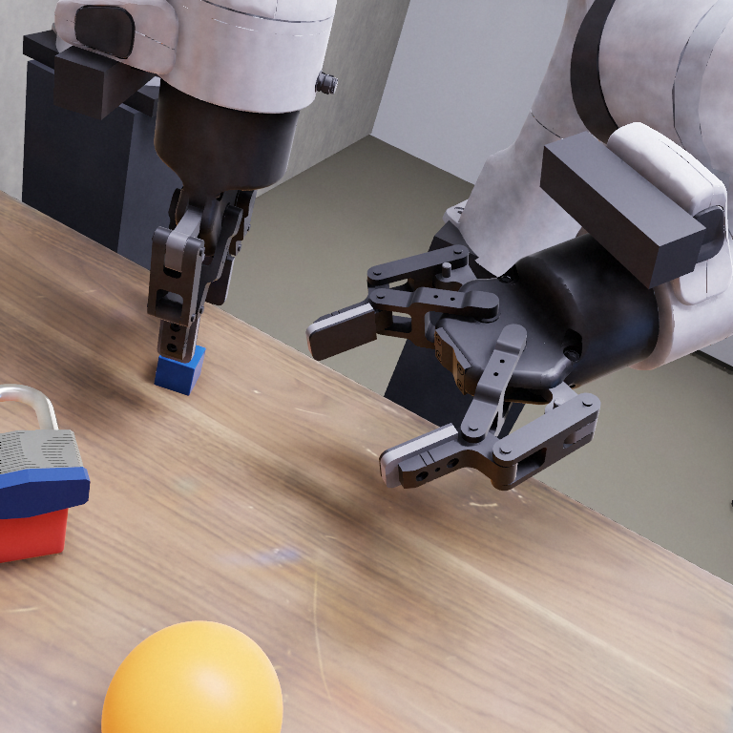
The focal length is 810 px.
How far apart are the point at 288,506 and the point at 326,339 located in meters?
0.125

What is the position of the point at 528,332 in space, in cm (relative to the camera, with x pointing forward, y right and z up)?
(41.2, 8.2, 1.7)

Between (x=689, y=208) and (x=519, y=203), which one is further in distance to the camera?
(x=519, y=203)

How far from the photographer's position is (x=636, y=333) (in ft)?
1.334

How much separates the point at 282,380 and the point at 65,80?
0.844 feet

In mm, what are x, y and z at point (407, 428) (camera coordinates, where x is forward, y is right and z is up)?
(590, 29, -45)

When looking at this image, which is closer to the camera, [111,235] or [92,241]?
[92,241]

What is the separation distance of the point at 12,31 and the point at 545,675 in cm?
139.9

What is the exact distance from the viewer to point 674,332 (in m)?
0.408

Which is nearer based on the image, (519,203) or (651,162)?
(651,162)

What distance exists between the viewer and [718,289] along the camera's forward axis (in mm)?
403

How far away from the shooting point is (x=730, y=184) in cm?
41.6

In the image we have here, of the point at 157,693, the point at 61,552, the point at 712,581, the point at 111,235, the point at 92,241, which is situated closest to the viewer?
the point at 157,693

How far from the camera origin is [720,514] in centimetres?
205.9

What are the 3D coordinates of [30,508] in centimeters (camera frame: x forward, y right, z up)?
(38.7, -16.0, -6.7)

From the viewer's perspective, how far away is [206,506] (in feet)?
1.579

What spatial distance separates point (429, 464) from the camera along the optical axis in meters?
0.368

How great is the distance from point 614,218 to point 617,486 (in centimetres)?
177.1

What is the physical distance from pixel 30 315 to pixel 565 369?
373 millimetres

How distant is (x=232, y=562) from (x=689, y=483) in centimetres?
191.4

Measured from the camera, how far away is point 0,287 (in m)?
0.578

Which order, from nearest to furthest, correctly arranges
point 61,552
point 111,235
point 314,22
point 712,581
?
point 314,22 → point 61,552 → point 712,581 → point 111,235

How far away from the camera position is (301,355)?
619 mm
